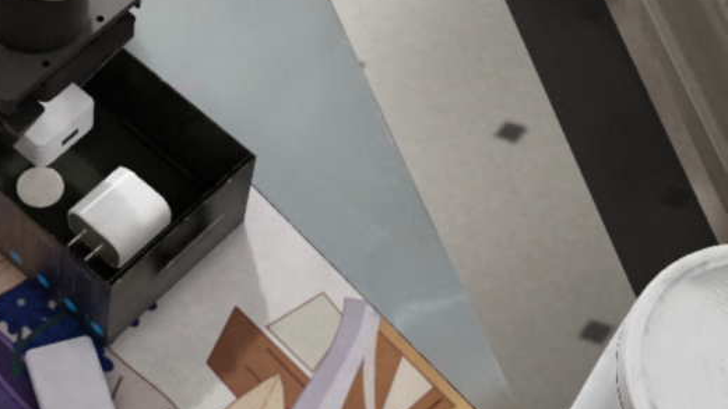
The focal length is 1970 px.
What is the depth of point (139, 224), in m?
1.103
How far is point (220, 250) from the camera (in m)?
1.132
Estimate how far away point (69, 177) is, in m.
1.145
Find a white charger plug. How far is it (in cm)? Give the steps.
Position in the image: (104, 221)
Endpoints: (87, 245), (151, 188)
Apparent size = √((151 − 87)² + (245 − 188)²) = 86 px
Actual size ≈ 4.9 cm
Depth = focal length × actual size ÷ apparent size = 1970 × 4.9 ÷ 86 = 112.2 cm
